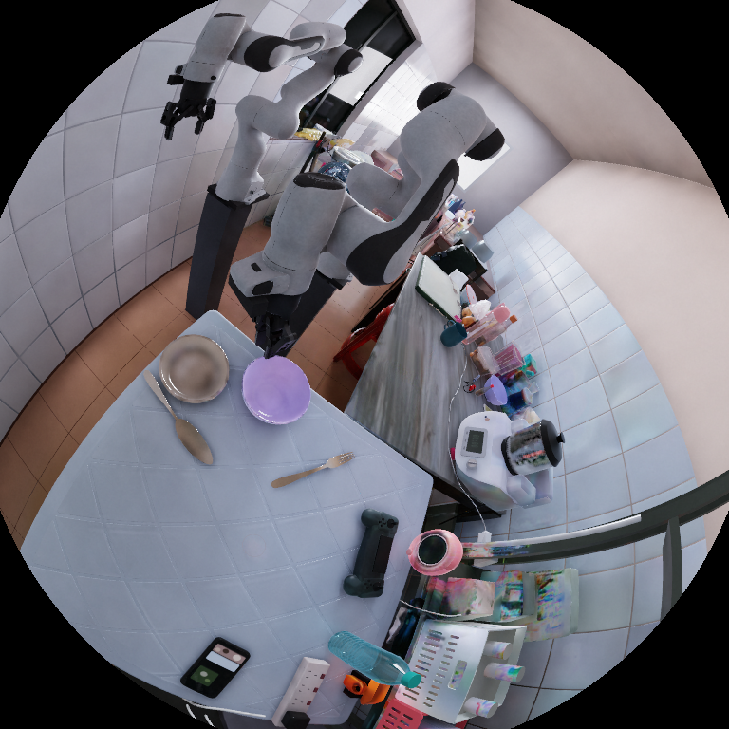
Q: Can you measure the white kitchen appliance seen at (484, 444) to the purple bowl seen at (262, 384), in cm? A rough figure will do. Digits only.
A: 71
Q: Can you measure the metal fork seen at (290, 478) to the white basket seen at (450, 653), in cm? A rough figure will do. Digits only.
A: 52
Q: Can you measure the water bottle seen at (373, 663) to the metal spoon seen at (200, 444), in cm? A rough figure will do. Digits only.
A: 52
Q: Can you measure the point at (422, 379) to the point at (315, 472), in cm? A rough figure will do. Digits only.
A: 53
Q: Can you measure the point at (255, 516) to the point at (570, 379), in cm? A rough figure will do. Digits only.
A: 136
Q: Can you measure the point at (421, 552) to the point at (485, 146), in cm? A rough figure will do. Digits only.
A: 90
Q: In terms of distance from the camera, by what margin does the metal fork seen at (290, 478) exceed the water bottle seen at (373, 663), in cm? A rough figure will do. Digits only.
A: 26
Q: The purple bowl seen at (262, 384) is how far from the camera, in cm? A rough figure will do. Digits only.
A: 57
